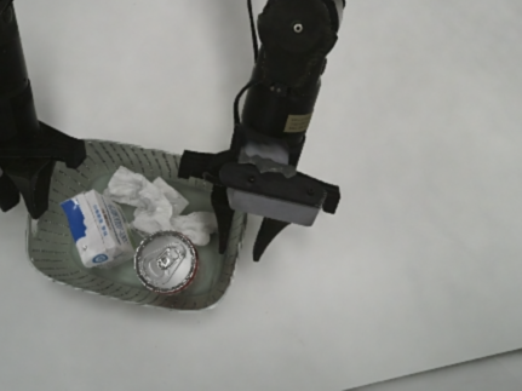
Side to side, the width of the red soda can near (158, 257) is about 0.057 m.
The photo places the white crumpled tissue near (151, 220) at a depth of 0.575 m.
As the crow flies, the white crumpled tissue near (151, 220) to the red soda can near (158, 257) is 0.117 m.
